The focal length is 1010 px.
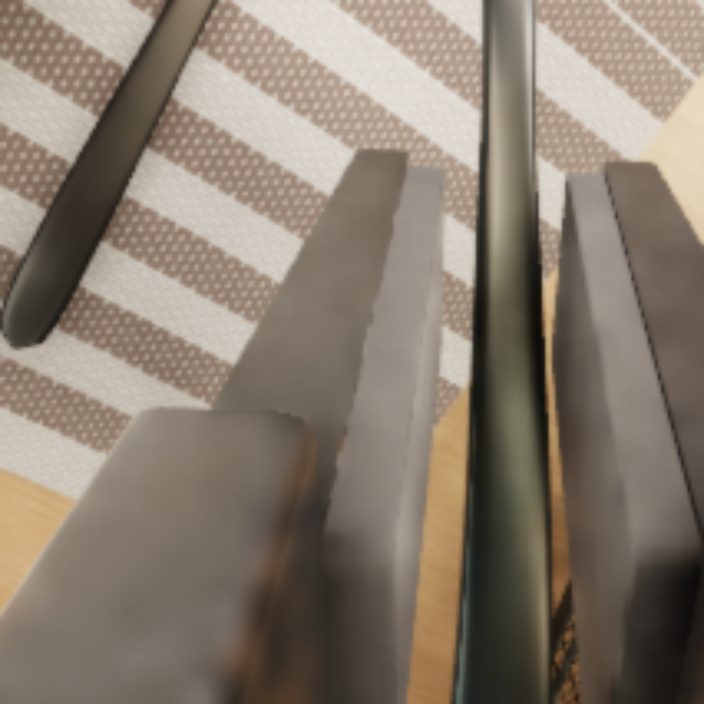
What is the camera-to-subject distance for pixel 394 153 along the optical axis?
84mm

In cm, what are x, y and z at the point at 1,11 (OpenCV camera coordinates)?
(-6.4, -6.3, 20.4)

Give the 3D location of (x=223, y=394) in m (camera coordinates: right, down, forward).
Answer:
(-0.006, 0.002, 0.051)

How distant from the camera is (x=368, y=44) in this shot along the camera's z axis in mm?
214

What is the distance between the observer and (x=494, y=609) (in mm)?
84

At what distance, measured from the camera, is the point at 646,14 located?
218 mm

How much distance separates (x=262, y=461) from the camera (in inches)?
1.43

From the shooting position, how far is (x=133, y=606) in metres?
0.030

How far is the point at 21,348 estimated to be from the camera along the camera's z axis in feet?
0.748

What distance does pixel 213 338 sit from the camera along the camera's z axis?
236 mm

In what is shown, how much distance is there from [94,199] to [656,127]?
12.4 centimetres

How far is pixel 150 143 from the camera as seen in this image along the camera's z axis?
0.217 metres

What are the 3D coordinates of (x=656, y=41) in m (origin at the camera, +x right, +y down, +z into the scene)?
(0.068, -0.069, 0.220)
